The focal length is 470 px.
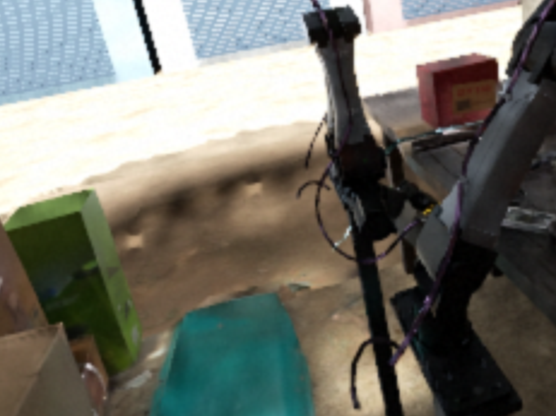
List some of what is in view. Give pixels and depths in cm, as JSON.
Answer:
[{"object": "red box", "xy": [465, 92], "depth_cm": 114.7}]

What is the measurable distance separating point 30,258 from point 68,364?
611 mm

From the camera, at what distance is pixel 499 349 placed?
4.866 ft

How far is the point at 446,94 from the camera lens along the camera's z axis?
3.769ft

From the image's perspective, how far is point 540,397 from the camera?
131.0cm

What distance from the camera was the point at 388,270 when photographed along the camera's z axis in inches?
78.25

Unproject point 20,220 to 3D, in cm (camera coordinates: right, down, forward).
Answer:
(-77.1, -0.5, 174.7)

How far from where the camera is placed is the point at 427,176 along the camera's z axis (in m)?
1.013

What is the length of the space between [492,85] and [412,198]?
1.799 feet

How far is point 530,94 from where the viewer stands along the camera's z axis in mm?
429

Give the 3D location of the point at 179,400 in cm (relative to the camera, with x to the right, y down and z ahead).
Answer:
(-23.7, 52.8, 163.0)

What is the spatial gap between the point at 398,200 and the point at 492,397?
1.342 feet

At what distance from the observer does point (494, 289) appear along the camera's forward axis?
170.5 cm

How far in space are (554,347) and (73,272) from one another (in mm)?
1557

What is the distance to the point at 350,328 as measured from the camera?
177.2 centimetres
